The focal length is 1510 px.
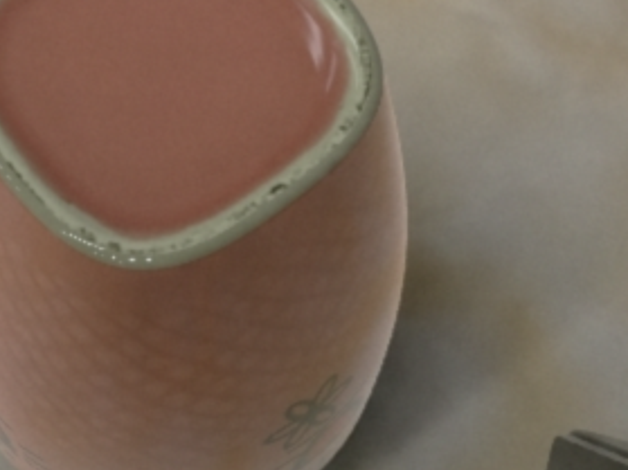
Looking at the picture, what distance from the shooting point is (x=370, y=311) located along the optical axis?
0.635 feet

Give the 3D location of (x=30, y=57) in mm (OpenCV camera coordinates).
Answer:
(-31, -20, 164)

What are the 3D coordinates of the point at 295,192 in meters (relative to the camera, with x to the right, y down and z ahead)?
(-0.002, -0.004, 0.158)

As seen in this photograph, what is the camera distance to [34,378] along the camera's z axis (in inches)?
7.25

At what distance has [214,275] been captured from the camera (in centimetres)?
15.9

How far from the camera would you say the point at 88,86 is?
0.16 meters

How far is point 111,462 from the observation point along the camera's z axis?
19.7cm

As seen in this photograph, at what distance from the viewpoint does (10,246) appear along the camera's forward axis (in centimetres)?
16.4

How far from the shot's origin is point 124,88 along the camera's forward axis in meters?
0.16

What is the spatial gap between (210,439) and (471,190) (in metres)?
0.09

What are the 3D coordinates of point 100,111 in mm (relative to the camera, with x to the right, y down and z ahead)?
(-23, -13, 162)

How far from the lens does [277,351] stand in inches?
7.07

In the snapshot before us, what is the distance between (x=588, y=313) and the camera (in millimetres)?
252

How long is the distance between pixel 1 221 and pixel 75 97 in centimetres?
1.6
